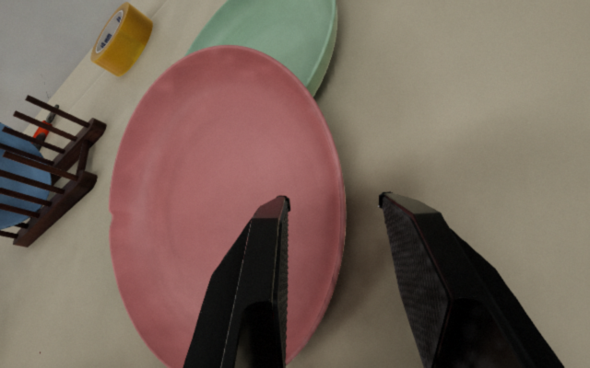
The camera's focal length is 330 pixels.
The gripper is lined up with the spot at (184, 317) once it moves nine centimetres to the left and thirteen centimetres down.
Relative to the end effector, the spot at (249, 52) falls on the left.
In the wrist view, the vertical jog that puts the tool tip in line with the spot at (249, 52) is four centimetres up.
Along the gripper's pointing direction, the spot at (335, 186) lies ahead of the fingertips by five centimetres.
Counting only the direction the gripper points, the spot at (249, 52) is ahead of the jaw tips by nine centimetres.
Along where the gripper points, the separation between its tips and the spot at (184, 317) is six centimetres.
